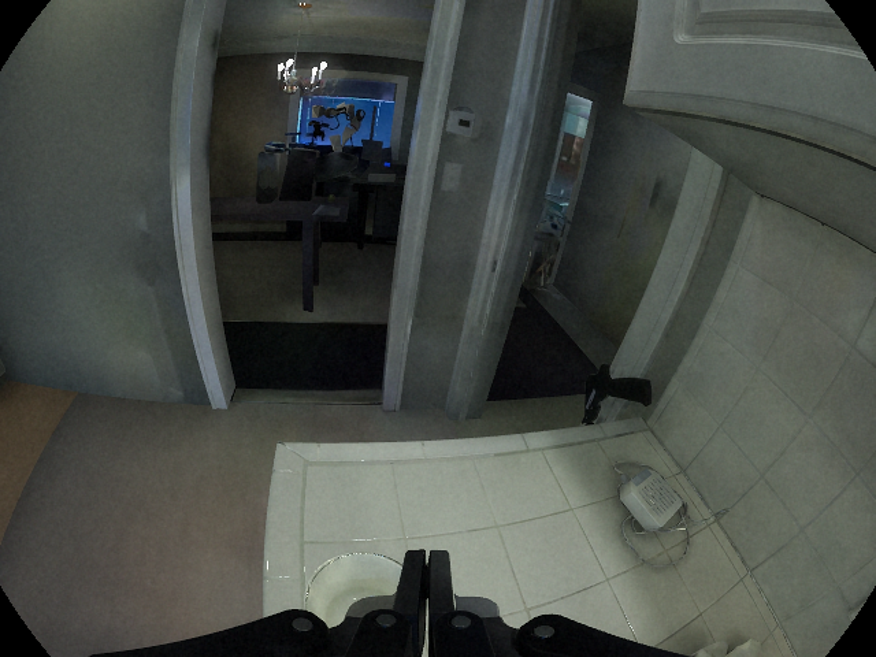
### Along the approach vector, what's the offset from the TCP to the point at x=279, y=455?
about 12.1 inches

### Q: lateral offset of the white power adapter seen at x=657, y=511 from the end effector's fingertips.
right: 11.7 inches

### how far ahead along the gripper direction is the white power adapter seen at x=657, y=511
about 10.8 inches

